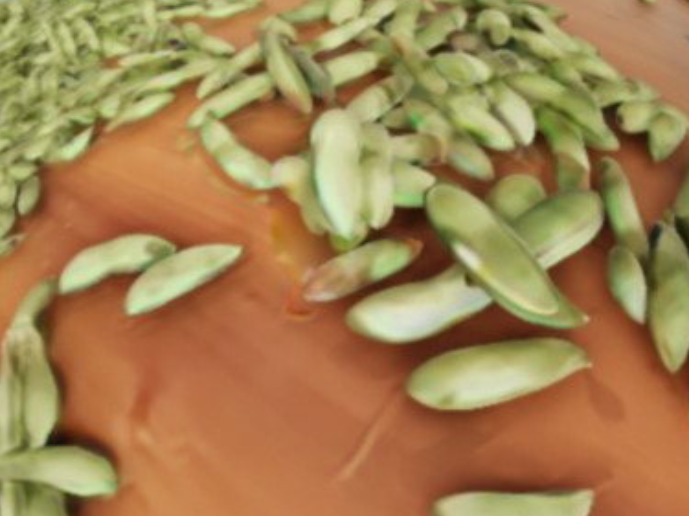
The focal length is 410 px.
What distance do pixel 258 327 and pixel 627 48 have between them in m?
0.200

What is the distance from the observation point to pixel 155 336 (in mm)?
90

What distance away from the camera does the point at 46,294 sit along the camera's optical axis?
9.7 cm

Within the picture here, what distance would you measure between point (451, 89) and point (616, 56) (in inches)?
3.89

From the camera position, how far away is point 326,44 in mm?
146

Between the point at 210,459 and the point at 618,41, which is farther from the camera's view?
the point at 618,41

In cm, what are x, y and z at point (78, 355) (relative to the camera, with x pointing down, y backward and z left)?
(2.4, -9.0, 7.0)

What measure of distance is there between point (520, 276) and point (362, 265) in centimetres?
3.2

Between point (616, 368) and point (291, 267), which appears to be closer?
point (616, 368)

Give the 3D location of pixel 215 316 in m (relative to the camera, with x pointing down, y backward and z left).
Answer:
(0.013, -0.091, 0.030)

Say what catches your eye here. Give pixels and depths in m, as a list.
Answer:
- green pod [463,232]: 0.079 m

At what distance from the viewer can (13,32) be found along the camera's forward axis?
0.659 ft

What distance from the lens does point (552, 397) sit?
71 millimetres

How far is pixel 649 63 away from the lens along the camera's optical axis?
5.46 inches

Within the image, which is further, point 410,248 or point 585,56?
point 585,56

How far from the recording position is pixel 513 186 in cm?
9.4

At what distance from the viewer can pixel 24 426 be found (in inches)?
2.75

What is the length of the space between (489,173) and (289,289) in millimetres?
58
